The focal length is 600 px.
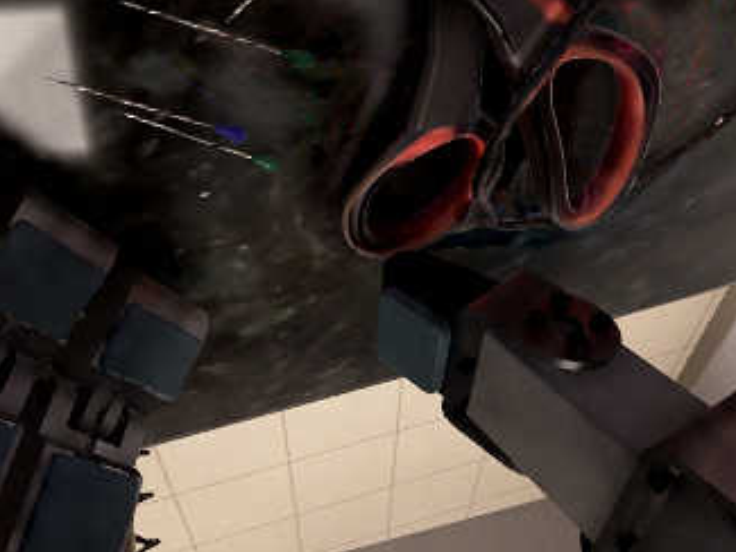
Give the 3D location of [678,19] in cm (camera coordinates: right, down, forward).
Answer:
(7.8, -6.8, 16.4)

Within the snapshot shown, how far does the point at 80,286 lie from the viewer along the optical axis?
12.2 cm

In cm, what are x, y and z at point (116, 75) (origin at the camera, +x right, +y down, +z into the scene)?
(-5.3, -4.2, 11.6)

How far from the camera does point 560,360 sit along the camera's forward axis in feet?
0.370

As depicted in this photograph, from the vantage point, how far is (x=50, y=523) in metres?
0.114

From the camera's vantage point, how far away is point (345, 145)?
15.0 cm

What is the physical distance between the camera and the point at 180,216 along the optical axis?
14.5cm

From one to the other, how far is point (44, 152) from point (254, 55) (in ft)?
0.167

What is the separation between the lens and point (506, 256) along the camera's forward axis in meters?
0.203

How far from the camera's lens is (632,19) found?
15.8cm

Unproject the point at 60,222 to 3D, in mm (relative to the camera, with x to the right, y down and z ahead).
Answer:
(-67, -12, 120)

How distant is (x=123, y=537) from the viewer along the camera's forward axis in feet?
0.415

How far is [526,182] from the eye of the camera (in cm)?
18.3
